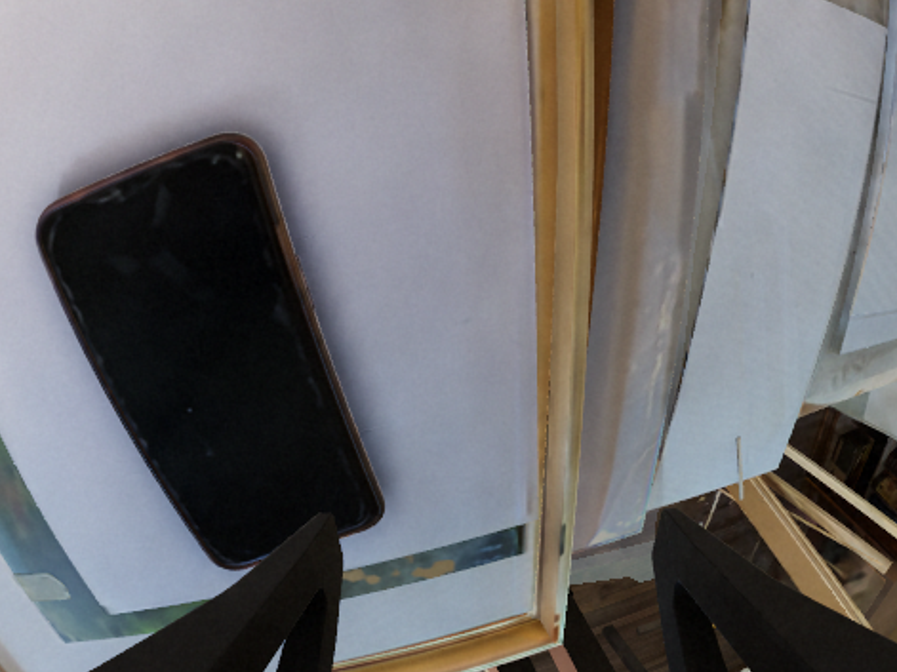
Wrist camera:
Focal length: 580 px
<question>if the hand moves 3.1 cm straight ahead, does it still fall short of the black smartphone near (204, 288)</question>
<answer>yep</answer>
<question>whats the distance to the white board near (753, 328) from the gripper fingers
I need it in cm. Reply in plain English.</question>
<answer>I'd put it at 21.7 cm.</answer>
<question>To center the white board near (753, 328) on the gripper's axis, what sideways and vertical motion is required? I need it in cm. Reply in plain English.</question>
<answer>The alignment correction needed for the white board near (753, 328) in the end effector's frame is 13.5 cm right and 3.1 cm down.</answer>
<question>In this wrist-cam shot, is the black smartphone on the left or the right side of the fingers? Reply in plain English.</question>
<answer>The black smartphone? left.</answer>
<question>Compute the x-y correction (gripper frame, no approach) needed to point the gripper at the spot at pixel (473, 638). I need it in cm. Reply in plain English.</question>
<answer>The alignment correction needed for the spot at pixel (473, 638) in the end effector's frame is 0.9 cm left and 18.9 cm down.</answer>
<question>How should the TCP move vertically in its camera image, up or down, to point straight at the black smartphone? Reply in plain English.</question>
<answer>It has to go up to point at the black smartphone.</answer>
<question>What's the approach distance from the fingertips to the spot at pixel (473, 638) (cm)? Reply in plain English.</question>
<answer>Estimated 10.6 cm.</answer>
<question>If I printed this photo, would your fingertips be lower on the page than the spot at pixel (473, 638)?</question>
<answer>Nope.</answer>
